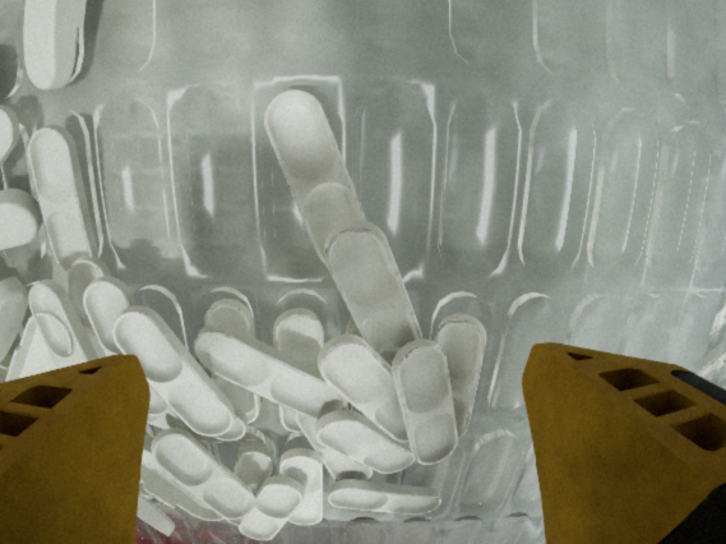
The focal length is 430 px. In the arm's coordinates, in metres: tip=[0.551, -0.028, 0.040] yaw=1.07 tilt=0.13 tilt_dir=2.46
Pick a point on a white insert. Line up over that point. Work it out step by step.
White insert: pixel (147, 340)
Going straight down, the gripper lands at: (328, 265)
Offset right in the picture ≈ -0.066 m
Offset up in the picture ≈ -0.023 m
Picture right, in the arm's axes = (cos(yaw), sin(yaw)) = (cos(1.07), sin(1.07)) = (0.480, 0.877)
Picture up, in the arm's axes = (-sin(yaw), cos(yaw)) = (-0.877, 0.480)
Move = offset right × picture right + offset up × picture up = -0.066 × (0.480, 0.877) + (-0.023) × (-0.877, 0.480) = (-0.012, -0.069) m
New position = tip + move = (0.551, -0.028) + (-0.012, -0.069) = (0.539, -0.097) m
Distance to move = √((-0.012)² + (-0.069)²) = 0.070 m
Lined up already (within 0.02 m)? 0.070 ≥ 0.02, so no
